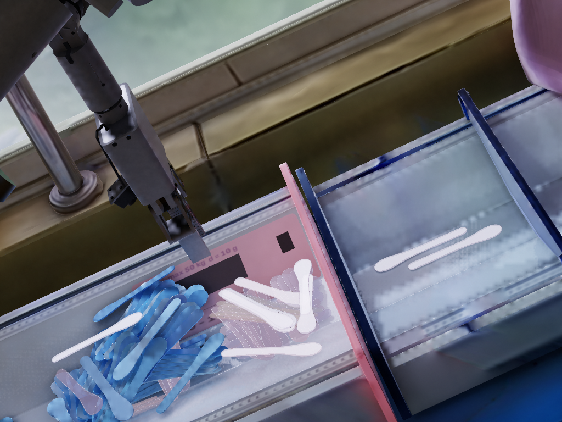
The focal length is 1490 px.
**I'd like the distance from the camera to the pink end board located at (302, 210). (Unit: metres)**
1.75 metres

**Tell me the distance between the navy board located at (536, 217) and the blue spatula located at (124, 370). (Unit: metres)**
0.49 metres

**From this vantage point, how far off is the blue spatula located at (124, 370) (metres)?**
1.67 metres

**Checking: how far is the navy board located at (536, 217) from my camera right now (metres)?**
1.67 metres

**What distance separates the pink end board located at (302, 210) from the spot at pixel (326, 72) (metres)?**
0.30 metres

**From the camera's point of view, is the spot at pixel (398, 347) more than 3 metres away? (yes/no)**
no

